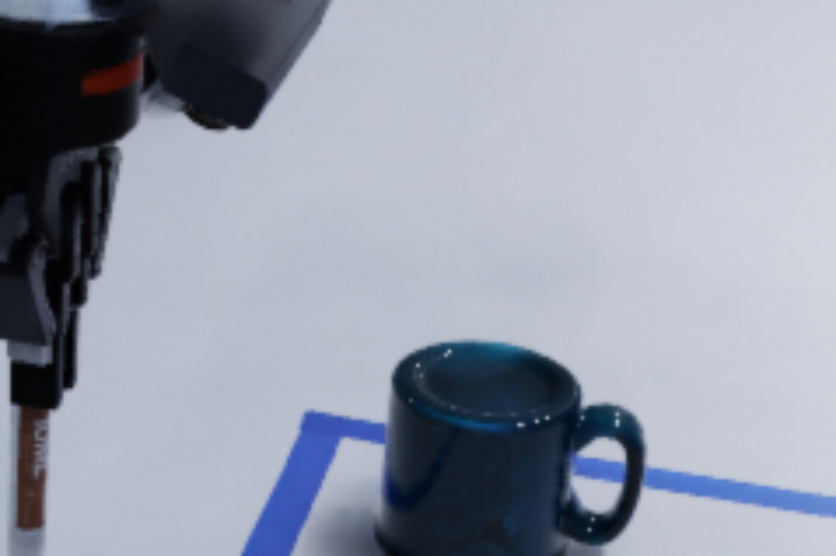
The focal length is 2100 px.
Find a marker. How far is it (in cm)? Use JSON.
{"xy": [29, 522], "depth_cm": 94.6}
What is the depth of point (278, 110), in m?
1.633
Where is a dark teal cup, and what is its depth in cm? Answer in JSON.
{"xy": [442, 505], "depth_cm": 102.8}
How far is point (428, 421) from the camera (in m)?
1.014
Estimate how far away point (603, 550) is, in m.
1.086
